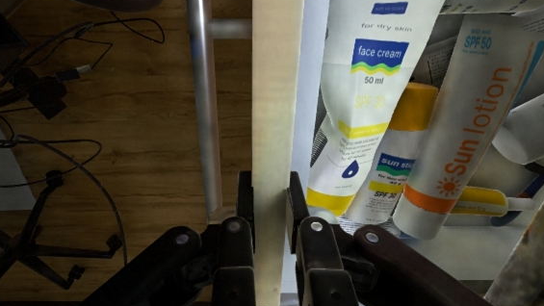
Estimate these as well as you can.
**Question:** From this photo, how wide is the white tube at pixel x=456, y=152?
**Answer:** 4.4cm.

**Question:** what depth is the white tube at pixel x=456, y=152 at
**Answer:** 18.0cm.

